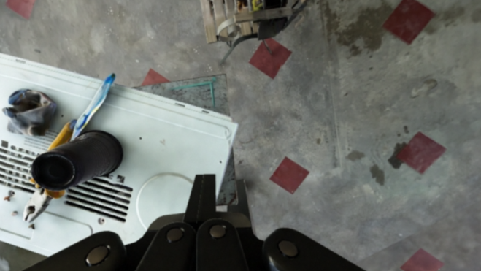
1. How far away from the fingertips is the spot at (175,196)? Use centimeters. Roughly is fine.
Distance from the claw tips to the spot at (175,196) is estimated at 21cm.
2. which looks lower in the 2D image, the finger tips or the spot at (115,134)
In the 2D image, the finger tips appear lower than the spot at (115,134).
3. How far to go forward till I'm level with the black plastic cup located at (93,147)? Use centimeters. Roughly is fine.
In the gripper's forward direction, the gap from the tips to the black plastic cup located at (93,147) measures 13cm.
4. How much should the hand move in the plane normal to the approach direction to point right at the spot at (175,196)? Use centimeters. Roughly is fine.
Aligning the claw with the spot at (175,196) in the end effector's frame takes 6cm left and 11cm down.
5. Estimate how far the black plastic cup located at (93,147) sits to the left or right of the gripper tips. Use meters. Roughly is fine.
In the left-right direction, the black plastic cup located at (93,147) is displaced from the claw by 0.16m left.
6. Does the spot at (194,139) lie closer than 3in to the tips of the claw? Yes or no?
No
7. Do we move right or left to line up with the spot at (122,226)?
Aligning the TCP with the spot at (122,226) requires a shift to the left.
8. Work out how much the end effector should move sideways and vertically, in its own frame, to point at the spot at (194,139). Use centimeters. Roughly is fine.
In the end effector's frame, pointing the fingers straight at the spot at (194,139) calls for a shift of 3cm left and 2cm down.
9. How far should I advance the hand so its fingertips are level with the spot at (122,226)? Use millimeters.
The gripper's remaining advance to be level with the spot at (122,226) is 165mm.
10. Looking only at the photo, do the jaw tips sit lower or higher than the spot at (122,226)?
The jaw tips are higher in the photo.
